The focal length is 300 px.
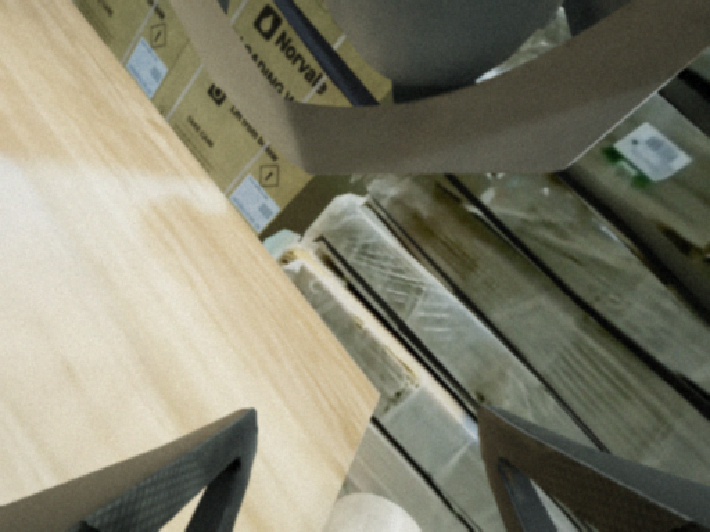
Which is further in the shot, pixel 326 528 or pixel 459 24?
pixel 326 528

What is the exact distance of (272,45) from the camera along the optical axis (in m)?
0.878

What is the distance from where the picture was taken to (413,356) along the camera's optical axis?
670 mm

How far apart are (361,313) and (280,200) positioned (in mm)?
512

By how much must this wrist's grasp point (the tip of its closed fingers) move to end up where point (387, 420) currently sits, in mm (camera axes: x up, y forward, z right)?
(-279, 541, 65)

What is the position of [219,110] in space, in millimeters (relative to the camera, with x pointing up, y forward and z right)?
(503, 963, -436)

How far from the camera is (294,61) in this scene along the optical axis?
87.1 centimetres

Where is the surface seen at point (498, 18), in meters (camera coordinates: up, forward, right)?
(0.015, 0.018, 0.008)

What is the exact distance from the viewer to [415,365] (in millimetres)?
642

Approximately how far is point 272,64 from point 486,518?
124.9 centimetres

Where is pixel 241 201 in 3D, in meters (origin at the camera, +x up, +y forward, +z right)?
(0.217, 1.006, -0.381)

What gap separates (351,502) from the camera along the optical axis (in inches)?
9.19

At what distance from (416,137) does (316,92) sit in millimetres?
995

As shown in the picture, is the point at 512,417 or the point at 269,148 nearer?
the point at 512,417

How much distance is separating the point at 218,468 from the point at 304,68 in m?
1.017

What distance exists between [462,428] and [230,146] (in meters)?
1.021

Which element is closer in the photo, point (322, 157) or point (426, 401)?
point (322, 157)

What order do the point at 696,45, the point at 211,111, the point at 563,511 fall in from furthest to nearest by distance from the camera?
the point at 211,111, the point at 563,511, the point at 696,45

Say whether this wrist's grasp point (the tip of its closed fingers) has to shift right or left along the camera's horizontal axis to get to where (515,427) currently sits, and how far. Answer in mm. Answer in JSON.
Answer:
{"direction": "right", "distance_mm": 36}

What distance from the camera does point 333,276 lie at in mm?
713

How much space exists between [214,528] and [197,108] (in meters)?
1.185

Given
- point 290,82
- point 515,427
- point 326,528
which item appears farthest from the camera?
point 290,82

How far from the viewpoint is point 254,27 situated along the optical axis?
882 millimetres

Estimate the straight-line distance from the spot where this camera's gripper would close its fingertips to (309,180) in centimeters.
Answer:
90.2

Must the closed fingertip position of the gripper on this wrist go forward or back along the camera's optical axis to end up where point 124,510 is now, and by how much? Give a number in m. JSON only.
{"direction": "back", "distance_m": 0.054}

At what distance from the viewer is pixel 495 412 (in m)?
0.087

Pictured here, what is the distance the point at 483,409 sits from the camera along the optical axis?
92 mm
